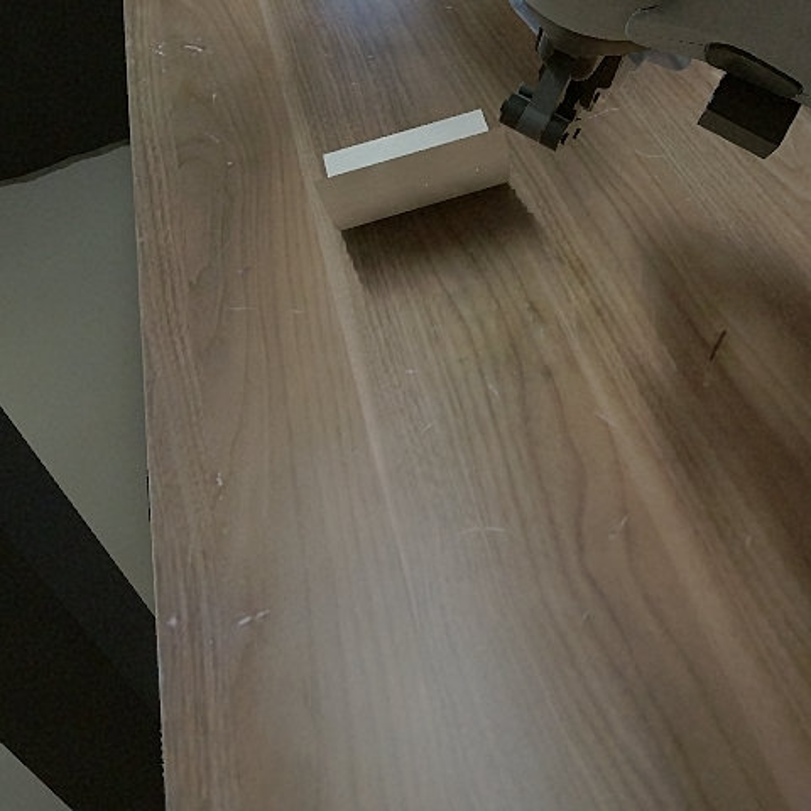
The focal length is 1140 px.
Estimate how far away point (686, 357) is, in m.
0.54
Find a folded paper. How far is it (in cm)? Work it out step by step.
Location: (450, 161)
Edge pixels: (319, 196), (506, 141)
Size in the image = √((506 − 319)² + (196 − 141)²) = 195 px
True size ≈ 10.1 cm
Depth = focal length × true size ÷ size in the image = 1140 × 10.1 ÷ 195 = 59.0 cm
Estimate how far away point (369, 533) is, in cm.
50.1
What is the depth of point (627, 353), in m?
0.55
